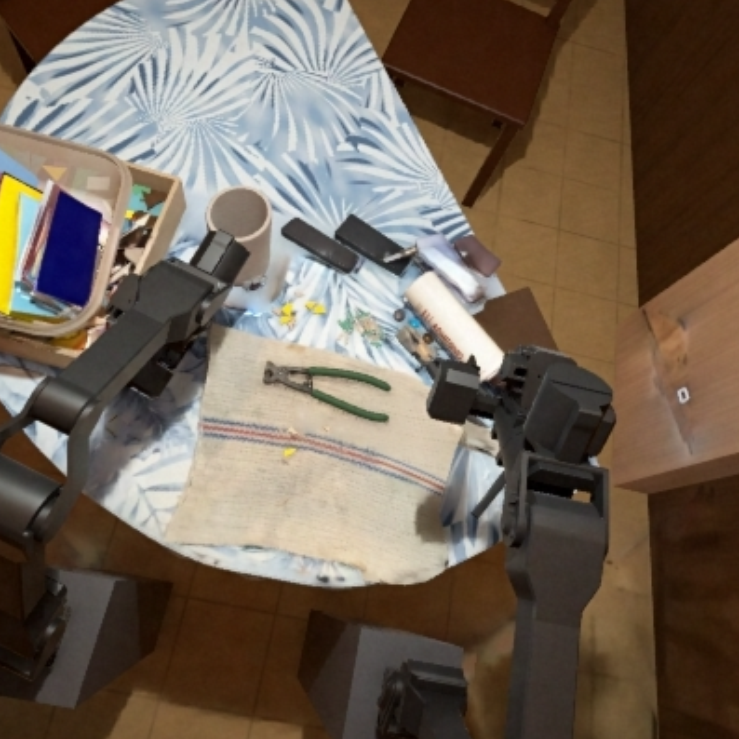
depth offset the dark blue tile at x=58, y=261 relative to point x=596, y=423 - 27.6 cm
line length the beige striped cloth at x=235, y=497 to point x=538, y=339 - 52.6 cm
depth to the beige striped cloth at x=235, y=497 - 94.7 cm
closest to lens, point x=248, y=375 or point x=555, y=373 - Point x=555, y=373
camera proximity point x=308, y=468 vs point x=56, y=522 - Point x=56, y=522
measured depth of point x=246, y=354 - 100.5 cm
spatial distance the dark blue tile at x=58, y=261 to point x=596, y=423 - 64.1 cm
distance from camera to point x=538, y=339 - 109.0 cm
